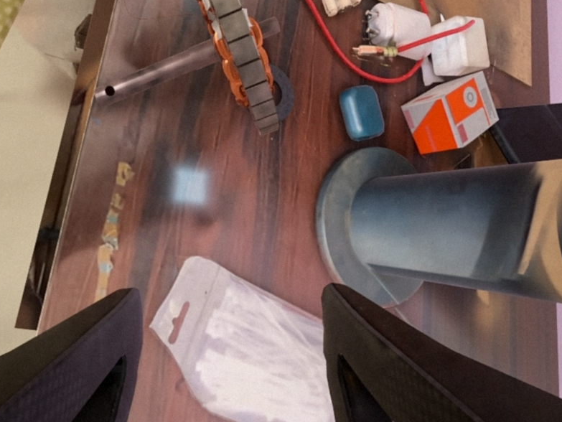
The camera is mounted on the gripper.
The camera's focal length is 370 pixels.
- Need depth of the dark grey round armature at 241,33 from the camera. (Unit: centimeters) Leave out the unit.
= 17.3
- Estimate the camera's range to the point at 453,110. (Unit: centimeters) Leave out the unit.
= 37.3
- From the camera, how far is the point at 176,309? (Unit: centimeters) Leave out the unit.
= 26.7
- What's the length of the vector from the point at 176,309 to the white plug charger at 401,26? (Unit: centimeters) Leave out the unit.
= 33.7
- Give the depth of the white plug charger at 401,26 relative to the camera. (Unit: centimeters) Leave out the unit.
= 37.3
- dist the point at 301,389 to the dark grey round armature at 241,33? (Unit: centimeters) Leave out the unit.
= 27.0
